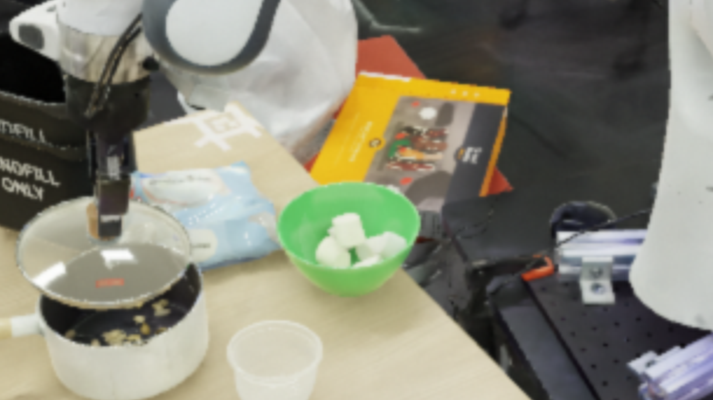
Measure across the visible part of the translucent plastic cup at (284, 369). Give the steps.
Real size ≈ 7.8 cm
Opposite edges: (233, 369), (317, 369)
Size in the image = 317 - 233 = 84 px
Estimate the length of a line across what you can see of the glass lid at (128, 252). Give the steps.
Real size ≈ 16.8 cm
Opposite edges: (14, 252), (191, 252)
Size in the image = 191 - 14 = 177 px
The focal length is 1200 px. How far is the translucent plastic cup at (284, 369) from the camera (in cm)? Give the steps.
Distance from the camera = focal length × real size / size in the image = 1200 × 7.8 / 84 = 111.4 cm
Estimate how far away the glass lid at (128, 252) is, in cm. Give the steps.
Distance from the camera = focal length × real size / size in the image = 1200 × 16.8 / 177 = 113.9 cm
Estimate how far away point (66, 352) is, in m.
1.161
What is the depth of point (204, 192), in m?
1.361
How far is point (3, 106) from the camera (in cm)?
127.9
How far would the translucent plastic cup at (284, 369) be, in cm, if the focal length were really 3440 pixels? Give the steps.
Distance from the camera = focal length × real size / size in the image = 3440 × 7.8 / 84 = 319.4 cm
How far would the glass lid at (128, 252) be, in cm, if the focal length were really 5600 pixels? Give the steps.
Distance from the camera = focal length × real size / size in the image = 5600 × 16.8 / 177 = 531.5 cm
